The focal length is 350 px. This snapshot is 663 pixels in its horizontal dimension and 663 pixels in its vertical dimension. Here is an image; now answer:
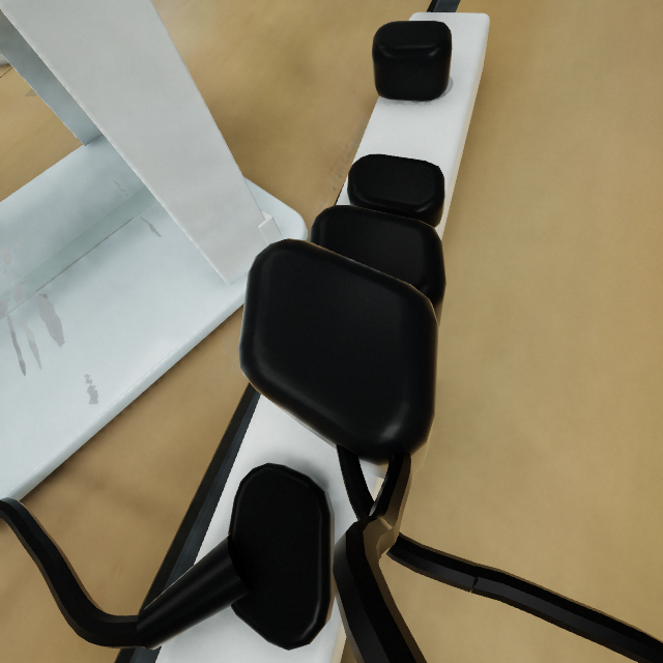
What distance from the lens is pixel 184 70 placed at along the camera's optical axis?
0.12 metres

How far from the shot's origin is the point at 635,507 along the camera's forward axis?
12.0cm

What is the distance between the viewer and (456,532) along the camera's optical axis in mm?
128

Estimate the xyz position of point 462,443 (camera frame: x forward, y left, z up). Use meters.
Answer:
(0.141, -0.053, -0.045)

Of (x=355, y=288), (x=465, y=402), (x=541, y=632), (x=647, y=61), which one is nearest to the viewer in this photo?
(x=355, y=288)

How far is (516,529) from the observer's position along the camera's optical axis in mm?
125

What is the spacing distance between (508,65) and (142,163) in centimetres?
25.6

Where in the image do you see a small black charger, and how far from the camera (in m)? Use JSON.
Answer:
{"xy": [408, 56], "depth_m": 0.173}

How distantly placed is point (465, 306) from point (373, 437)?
0.12 metres

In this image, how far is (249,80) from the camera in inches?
12.34

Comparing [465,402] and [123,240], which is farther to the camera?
[123,240]

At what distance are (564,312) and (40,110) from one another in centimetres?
53.0

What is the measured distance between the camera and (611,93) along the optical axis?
8.31 inches

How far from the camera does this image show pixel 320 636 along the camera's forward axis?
0.314 ft

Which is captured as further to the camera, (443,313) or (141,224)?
(141,224)

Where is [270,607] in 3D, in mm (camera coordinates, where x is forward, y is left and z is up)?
(91, 16, -72)

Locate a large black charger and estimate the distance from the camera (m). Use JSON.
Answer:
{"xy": [342, 334], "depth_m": 0.076}

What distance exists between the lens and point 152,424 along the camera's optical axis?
17.5cm

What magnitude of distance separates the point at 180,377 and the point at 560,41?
33.3 cm

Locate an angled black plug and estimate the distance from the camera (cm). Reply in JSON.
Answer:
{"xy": [272, 509], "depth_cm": 10.2}
